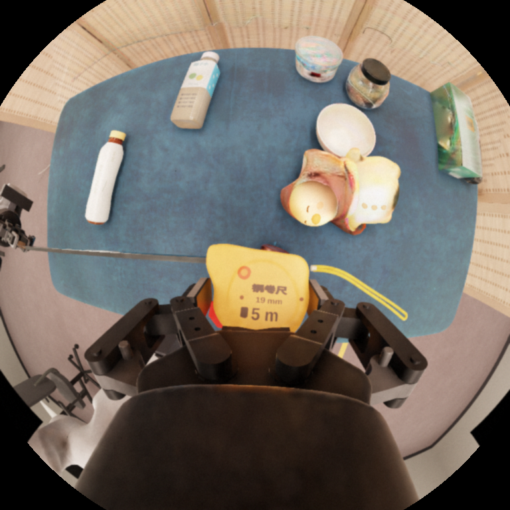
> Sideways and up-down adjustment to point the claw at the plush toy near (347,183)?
Go 134 mm to the right and 102 mm up.
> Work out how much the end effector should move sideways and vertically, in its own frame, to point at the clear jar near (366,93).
The alignment correction needed for the clear jar near (366,93) in the gripper's frame is 214 mm to the right and 309 mm up.
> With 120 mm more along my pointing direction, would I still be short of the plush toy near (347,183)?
Yes.
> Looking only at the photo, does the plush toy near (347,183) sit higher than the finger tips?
Yes.
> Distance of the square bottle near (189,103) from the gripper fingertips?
375 mm.
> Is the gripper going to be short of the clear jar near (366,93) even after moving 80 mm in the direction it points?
Yes.
